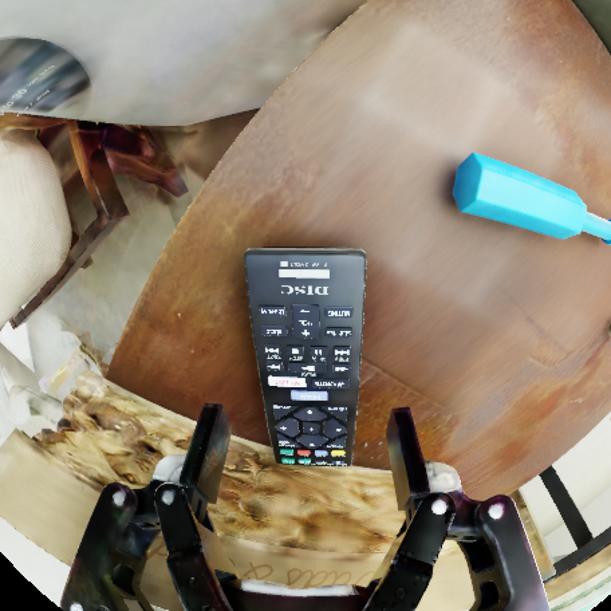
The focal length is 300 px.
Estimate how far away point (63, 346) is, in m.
0.84
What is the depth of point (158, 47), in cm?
18.1
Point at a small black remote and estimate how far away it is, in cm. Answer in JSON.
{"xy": [311, 395], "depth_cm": 12.5}
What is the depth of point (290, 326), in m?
0.12
